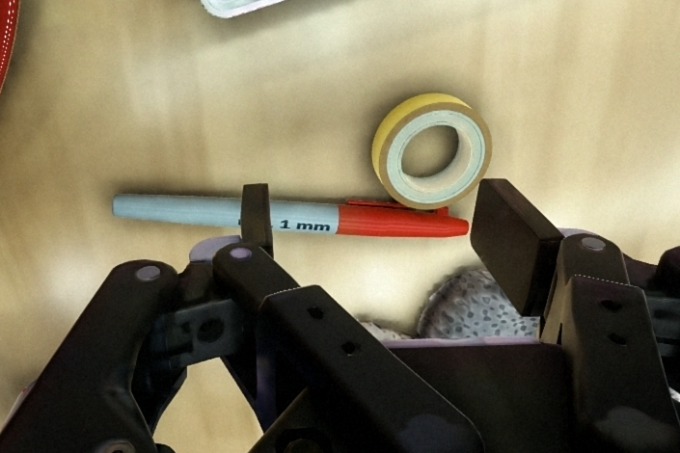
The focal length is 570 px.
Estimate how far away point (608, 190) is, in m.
0.24
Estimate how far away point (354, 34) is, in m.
0.20
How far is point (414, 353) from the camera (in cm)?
9.4
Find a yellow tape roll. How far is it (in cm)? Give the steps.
Pixel: (468, 178)
Edge pixels: (388, 193), (472, 109)
Apparent span = √((472 - 388)² + (193 - 109)²) = 119 px
Actual span ≈ 4.2 cm
Depth = focal length × actual span / apparent span = 570 × 4.2 / 119 = 20.1 cm
